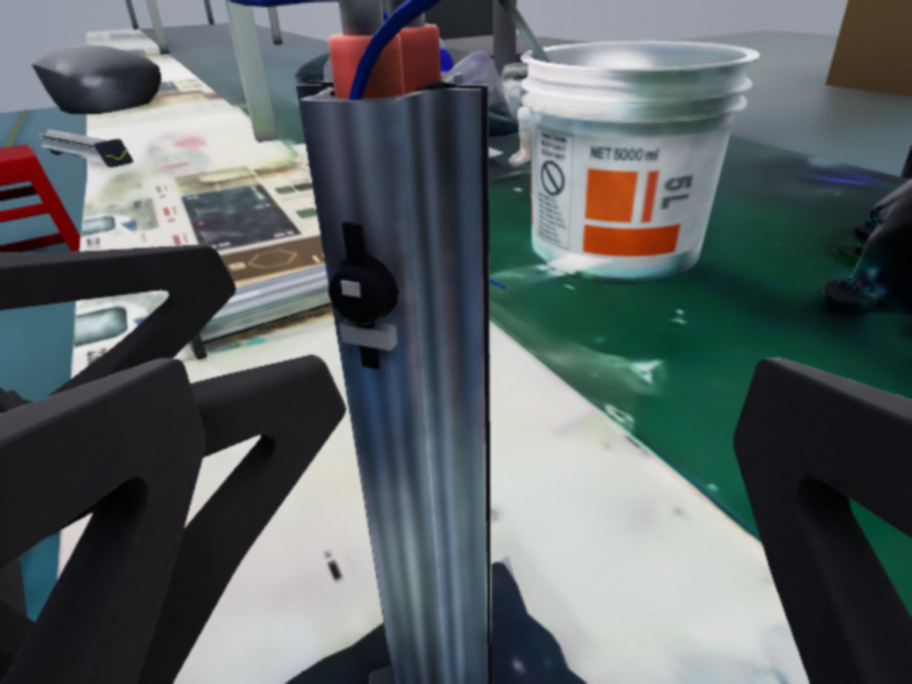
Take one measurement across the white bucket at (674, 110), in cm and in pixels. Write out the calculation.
Physical size ≈ 19.5 cm
Opposite edges: (520, 146), (720, 169)
Apparent size = √((720 − 520)² + (169 − 146)²) = 201 px
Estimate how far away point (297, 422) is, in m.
0.106
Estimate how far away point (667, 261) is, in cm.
59.8
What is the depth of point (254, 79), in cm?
112.9
